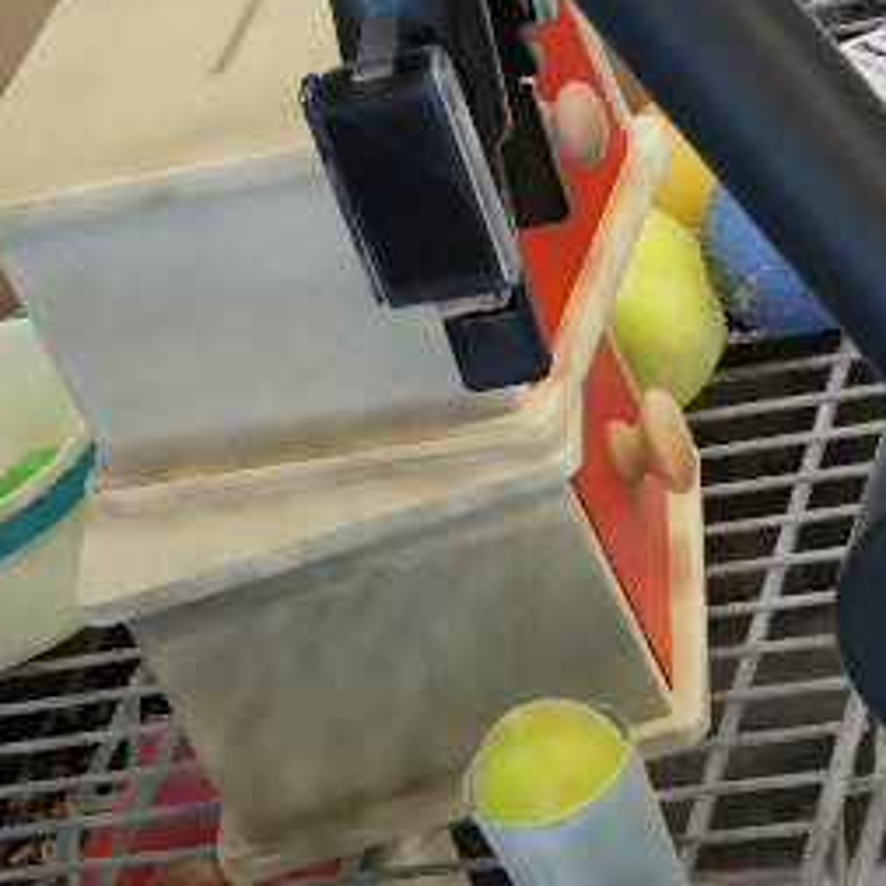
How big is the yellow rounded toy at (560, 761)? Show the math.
Physical span: about 3.8 cm
Opposite edges: (476, 761), (622, 761)
Apparent span = 622 - 476 = 146 px
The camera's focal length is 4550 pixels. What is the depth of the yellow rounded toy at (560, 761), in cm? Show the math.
Depth = focal length * physical span / apparent span = 4550 * 3.8 / 146 = 118.4 cm
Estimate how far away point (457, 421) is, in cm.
125.7
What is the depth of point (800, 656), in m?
1.89
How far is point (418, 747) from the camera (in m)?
1.31
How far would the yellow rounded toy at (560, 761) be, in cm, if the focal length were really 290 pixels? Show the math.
Depth = focal length * physical span / apparent span = 290 * 3.8 / 146 = 7.5 cm
